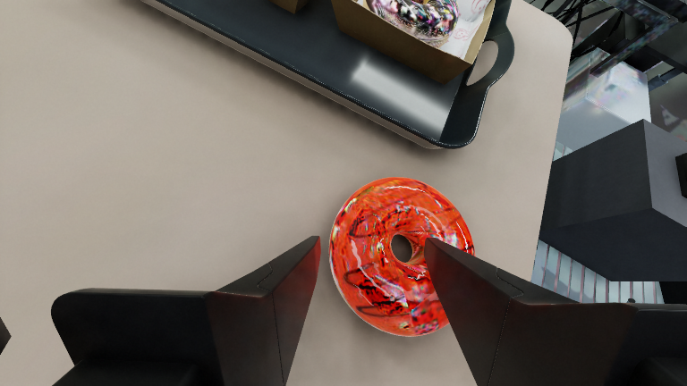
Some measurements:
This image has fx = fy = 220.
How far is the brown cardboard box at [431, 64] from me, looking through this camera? Depth: 20.7 cm.
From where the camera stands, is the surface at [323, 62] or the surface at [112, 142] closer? The surface at [112, 142] is nearer the lens.
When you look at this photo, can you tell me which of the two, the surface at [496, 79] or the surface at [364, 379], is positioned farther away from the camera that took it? The surface at [496, 79] is the farther one.
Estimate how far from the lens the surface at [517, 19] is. 30.9 cm from the camera.
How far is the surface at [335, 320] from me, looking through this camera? 13.3 cm or so.
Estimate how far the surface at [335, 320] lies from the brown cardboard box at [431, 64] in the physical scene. I'd say 22.8 cm.
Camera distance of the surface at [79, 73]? Roughly 16.1 cm from the viewpoint.
